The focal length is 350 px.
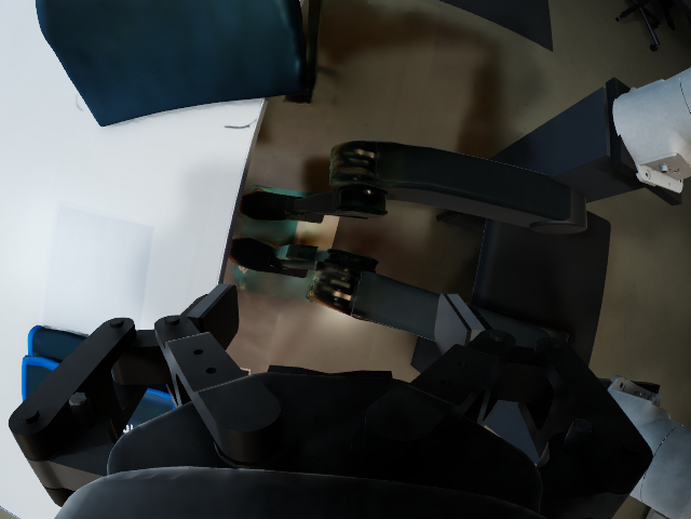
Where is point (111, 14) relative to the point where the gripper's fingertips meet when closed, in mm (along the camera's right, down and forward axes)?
(-188, -220, 40)

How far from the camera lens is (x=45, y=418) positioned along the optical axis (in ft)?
0.158

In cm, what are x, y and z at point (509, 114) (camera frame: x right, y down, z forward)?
(66.3, -58.9, 122.7)

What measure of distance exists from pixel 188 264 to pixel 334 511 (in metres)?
0.377

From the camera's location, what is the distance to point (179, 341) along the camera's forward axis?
7.9cm

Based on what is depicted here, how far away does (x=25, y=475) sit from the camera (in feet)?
0.991

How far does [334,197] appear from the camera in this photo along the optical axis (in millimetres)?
675

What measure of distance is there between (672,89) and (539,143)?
34.9 cm

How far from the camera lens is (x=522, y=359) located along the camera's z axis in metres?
0.095

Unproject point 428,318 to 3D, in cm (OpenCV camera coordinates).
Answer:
(13.9, 9.9, 57.0)

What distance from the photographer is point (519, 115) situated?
1234mm

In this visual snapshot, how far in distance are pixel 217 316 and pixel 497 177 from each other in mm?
597

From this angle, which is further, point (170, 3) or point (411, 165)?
point (411, 165)

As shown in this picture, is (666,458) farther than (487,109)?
No

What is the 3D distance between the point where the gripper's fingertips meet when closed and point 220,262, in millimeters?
247

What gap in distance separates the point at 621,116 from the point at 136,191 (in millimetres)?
701

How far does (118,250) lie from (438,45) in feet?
4.523

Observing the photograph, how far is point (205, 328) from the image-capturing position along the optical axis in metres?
0.108

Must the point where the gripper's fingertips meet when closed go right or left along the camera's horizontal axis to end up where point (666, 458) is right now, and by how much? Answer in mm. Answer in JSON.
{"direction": "right", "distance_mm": 364}

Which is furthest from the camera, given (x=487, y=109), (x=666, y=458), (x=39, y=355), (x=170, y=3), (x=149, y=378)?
(x=487, y=109)

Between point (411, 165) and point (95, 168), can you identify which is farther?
point (411, 165)

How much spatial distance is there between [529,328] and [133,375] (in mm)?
635

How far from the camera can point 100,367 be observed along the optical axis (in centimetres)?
7.2

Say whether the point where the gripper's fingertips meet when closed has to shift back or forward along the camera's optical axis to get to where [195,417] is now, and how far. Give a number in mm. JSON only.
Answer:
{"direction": "back", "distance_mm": 89}

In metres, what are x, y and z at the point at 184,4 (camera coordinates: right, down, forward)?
(-0.129, -0.204, 0.207)

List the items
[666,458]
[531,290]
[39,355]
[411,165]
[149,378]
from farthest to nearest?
[531,290]
[411,165]
[39,355]
[666,458]
[149,378]

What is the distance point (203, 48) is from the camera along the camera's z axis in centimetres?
25.9
